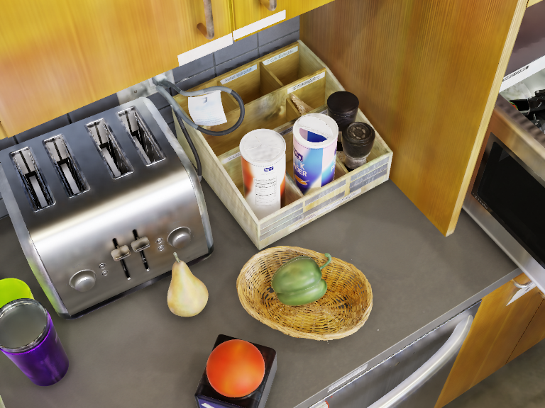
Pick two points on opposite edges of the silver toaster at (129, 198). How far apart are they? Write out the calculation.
Physical size ≈ 28.9 cm
Opposite edges: (19, 241), (196, 173)
Apparent size = √((196 − 19)² + (241 − 173)²) = 190 px
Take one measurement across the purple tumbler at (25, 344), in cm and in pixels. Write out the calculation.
Physical size ≈ 7.8 cm
Opposite edges: (5, 354), (56, 332)
Apparent size = √((56 − 5)² + (354 − 332)²) = 56 px
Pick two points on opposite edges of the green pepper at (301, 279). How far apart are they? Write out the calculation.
Physical size ≈ 8.3 cm
Opposite edges: (271, 283), (321, 278)
Apparent size = √((321 − 271)² + (283 − 278)²) = 50 px
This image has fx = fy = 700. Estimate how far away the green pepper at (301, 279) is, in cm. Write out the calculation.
Depth = focal length × physical size ÷ apparent size = 700 × 8.3 ÷ 50 = 116.2 cm
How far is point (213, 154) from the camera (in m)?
1.256
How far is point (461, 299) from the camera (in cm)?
120.4
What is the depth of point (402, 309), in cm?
119.5
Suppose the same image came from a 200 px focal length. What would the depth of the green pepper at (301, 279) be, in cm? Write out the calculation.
Depth = focal length × physical size ÷ apparent size = 200 × 8.3 ÷ 50 = 33.2 cm
